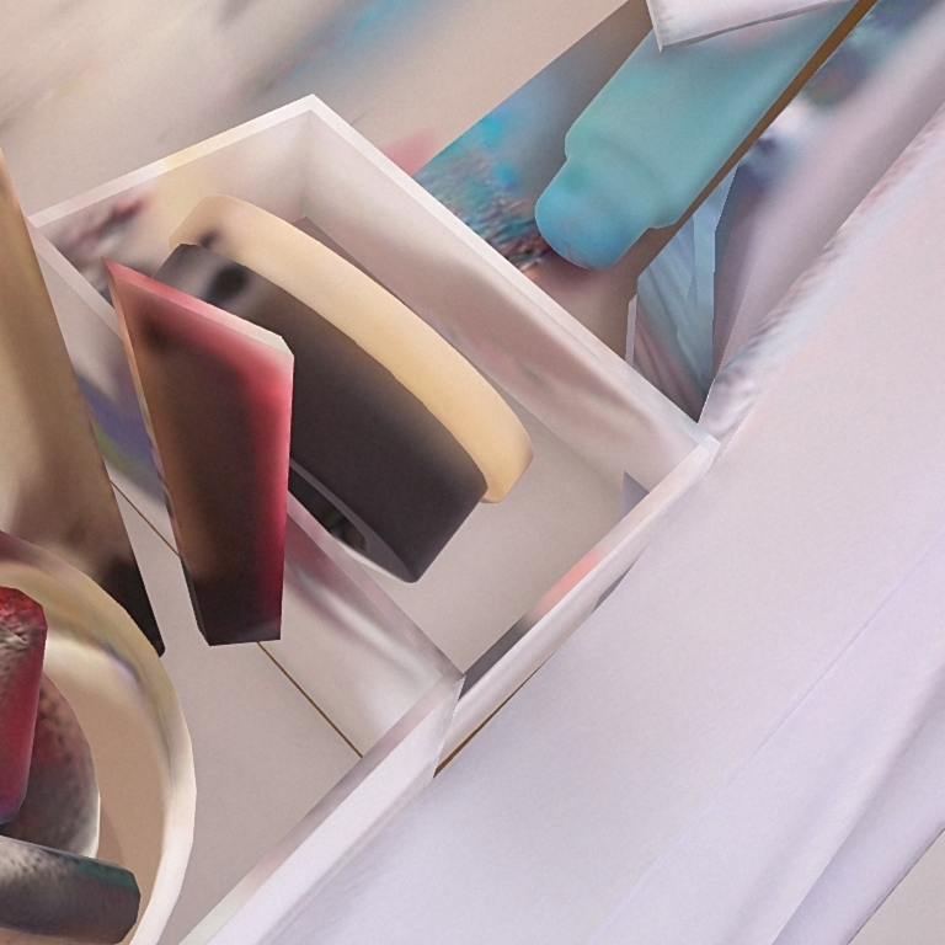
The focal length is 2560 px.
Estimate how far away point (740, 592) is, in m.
0.51
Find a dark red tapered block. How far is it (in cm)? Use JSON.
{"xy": [244, 386], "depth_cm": 41.2}
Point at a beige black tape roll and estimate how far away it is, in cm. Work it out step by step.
Pixel: (275, 254)
Opposite edges: (195, 204), (525, 470)
Size in pixels = √((525 - 195)² + (470 - 204)²) = 424 px
Actual size ≈ 8.2 cm
Depth = focal length · actual size / size in pixels = 2560 · 8.2 / 424 = 49.5 cm
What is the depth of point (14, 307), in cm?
44.0
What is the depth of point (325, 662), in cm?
50.5
